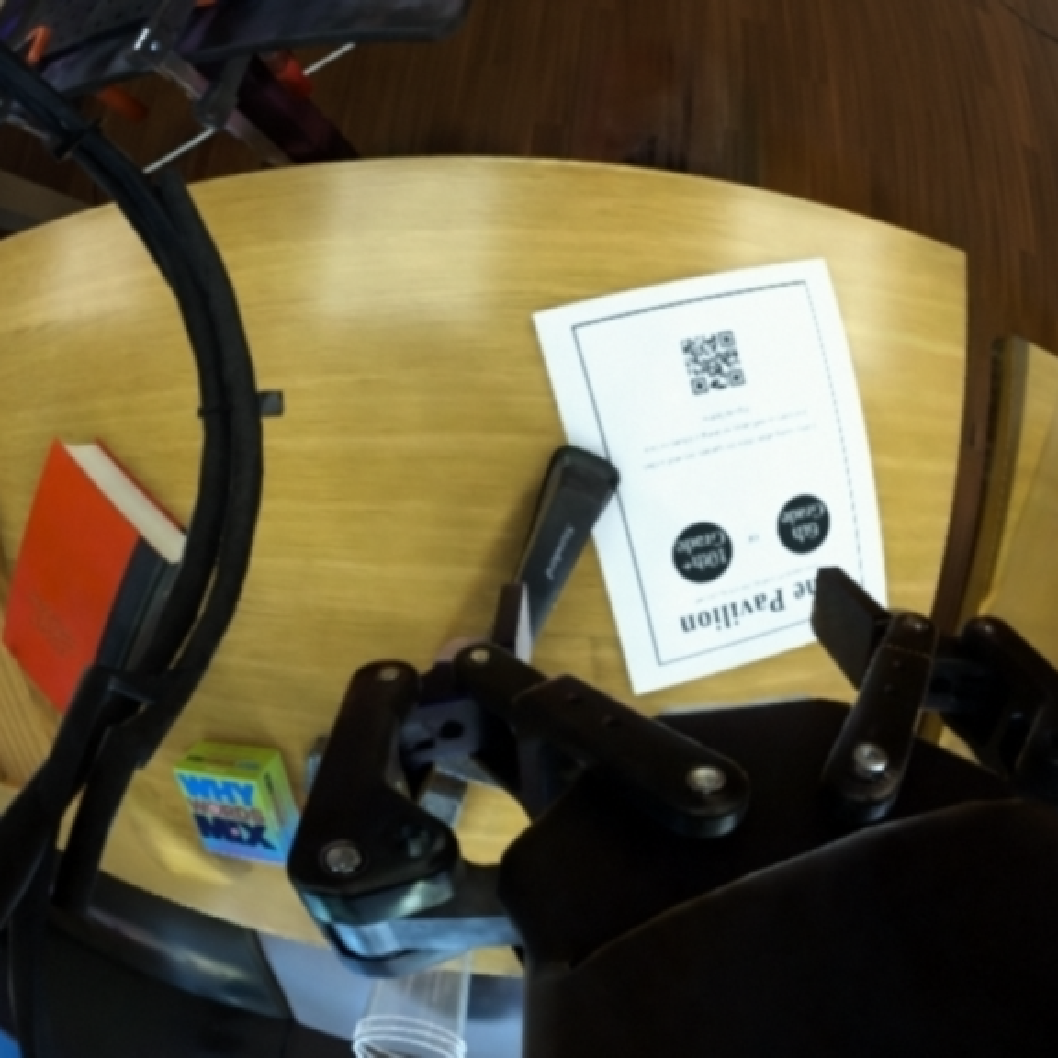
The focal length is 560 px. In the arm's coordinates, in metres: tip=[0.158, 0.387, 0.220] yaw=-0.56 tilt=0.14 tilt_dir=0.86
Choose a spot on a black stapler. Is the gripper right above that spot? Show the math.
Black stapler: pixel (559, 520)
Spot straight below the gripper: (606, 497)
Offset right in the image ≈ -0.033 m
Offset up in the image ≈ -0.005 m
Image right, in the arm's axes = (cos(yaw), sin(yaw)) = (cos(-0.56), sin(-0.56)) = (0.847, -0.531)
Image up, in the arm's axes = (-sin(yaw), cos(yaw)) = (0.531, 0.847)
Move = offset right · image right + offset up · image up = -0.033 · (0.847, -0.531) + (-0.005) · (0.531, 0.847) = (-0.031, 0.013) m
Target = tip + move = (0.158, 0.387) + (-0.031, 0.013) = (0.127, 0.400) m
Distance to move = √((-0.031)² + 0.013²) = 0.034 m
Lined up (within 0.02 m)? 0.034 ≥ 0.02, so no
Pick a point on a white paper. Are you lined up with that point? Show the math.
White paper: pixel (708, 388)
Spot straight below the gripper: (606, 497)
Offset right in the image ≈ 0.073 m
Offset up in the image ≈ 0.070 m
Image right, in the arm's axes = (cos(yaw), sin(yaw)) = (cos(-0.56), sin(-0.56)) = (0.847, -0.531)
Image up, in the arm's axes = (-sin(yaw), cos(yaw)) = (0.531, 0.847)
Move = offset right · image right + offset up · image up = 0.073 · (0.847, -0.531) + 0.070 · (0.531, 0.847) = (0.099, 0.021) m
Target = tip + move = (0.158, 0.387) + (0.099, 0.021) = (0.257, 0.408) m
Distance to move = √(0.099² + 0.021²) = 0.101 m
Lined up (within 0.02 m)? 0.101 ≥ 0.02, so no
